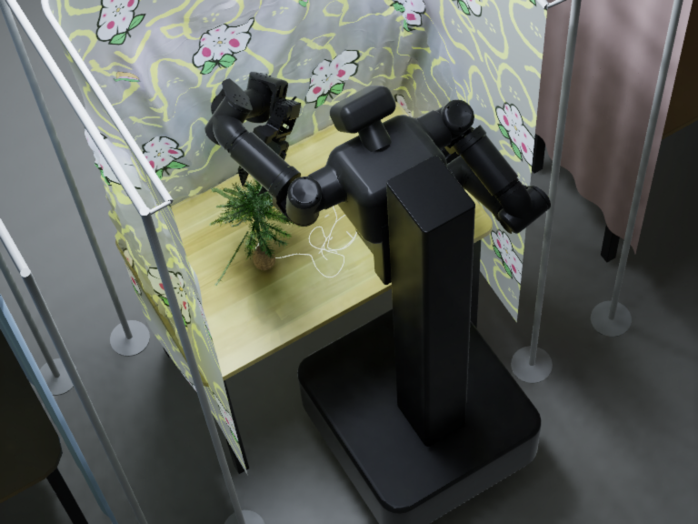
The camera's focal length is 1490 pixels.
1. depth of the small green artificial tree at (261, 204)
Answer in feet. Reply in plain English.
That's 13.7 feet.
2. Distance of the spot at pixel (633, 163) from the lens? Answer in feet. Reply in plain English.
The depth is 14.9 feet.
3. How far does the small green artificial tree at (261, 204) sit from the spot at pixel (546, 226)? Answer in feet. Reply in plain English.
roughly 2.7 feet
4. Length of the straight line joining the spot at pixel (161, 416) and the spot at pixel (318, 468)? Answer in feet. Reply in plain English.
About 1.9 feet, straight-line.
